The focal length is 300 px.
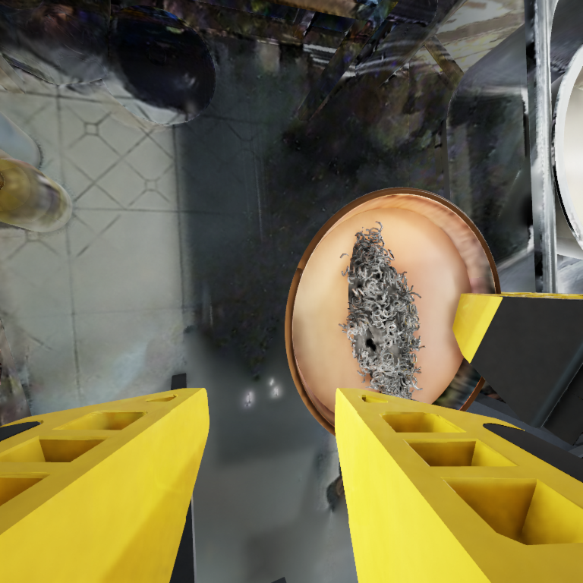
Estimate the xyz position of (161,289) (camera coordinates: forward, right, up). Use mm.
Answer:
(929, -403, 6)

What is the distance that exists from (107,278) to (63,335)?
19.6 centimetres

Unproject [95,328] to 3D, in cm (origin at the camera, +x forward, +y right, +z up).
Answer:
(87.4, -57.1, -10.7)

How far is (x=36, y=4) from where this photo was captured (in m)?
0.688

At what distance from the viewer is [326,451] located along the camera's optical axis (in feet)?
3.817

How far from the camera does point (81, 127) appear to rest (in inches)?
32.88

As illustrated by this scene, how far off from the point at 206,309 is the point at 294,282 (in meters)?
0.904

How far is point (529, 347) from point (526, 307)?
1.7 cm

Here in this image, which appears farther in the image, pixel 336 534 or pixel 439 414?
pixel 336 534

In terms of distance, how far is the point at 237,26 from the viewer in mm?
962

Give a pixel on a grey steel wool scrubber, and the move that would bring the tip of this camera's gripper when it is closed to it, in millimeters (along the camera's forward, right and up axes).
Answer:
(384, 337), offset (55, 48, 10)

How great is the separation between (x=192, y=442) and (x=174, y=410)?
1.5 centimetres

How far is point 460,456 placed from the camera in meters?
0.047

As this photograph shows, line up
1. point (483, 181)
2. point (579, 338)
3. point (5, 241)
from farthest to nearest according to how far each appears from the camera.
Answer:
point (5, 241) > point (483, 181) > point (579, 338)

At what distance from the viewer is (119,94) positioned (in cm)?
79.0

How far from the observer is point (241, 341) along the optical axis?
3.363 ft

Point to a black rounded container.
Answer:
(144, 52)

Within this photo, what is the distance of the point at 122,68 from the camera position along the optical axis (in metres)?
0.774

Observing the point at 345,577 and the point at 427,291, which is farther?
the point at 345,577
